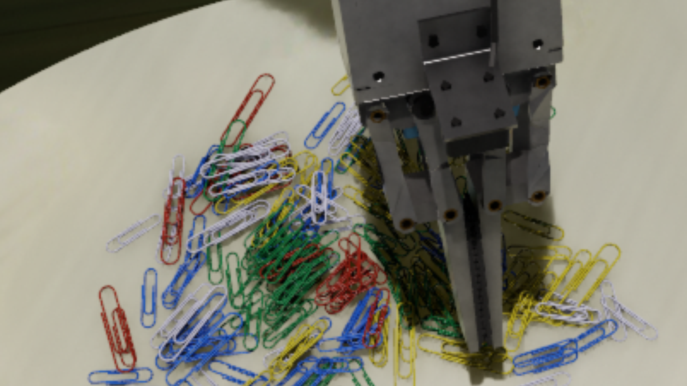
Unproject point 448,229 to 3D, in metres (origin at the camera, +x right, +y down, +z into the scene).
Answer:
(0.043, 0.015, 0.585)

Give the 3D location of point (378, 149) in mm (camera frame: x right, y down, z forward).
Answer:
(14, -17, 552)

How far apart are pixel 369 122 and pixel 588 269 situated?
7.53 inches

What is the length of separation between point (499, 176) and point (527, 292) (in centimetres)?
13.3

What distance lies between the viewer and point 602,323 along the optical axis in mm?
673

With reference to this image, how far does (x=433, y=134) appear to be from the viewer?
21.64 inches

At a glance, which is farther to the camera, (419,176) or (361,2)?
(419,176)

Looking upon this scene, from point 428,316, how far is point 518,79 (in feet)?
0.564

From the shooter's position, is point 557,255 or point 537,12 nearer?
point 537,12

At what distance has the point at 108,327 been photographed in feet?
2.292

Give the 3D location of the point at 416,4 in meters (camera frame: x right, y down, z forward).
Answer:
(0.026, -0.068, 0.510)

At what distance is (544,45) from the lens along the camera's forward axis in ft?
1.733

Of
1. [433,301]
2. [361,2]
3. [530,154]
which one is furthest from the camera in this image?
[433,301]

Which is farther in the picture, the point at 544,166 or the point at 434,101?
the point at 544,166

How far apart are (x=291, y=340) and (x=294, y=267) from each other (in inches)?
1.47

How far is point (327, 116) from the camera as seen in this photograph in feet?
2.429

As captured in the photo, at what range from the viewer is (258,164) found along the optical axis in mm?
720

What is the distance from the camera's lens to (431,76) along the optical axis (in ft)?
1.702

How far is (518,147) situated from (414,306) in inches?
4.91

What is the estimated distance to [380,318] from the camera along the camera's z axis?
2.224 feet

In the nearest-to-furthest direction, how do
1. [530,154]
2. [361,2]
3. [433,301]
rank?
1. [361,2]
2. [530,154]
3. [433,301]

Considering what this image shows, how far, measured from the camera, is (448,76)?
0.518 m

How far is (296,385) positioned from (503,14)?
9.22 inches
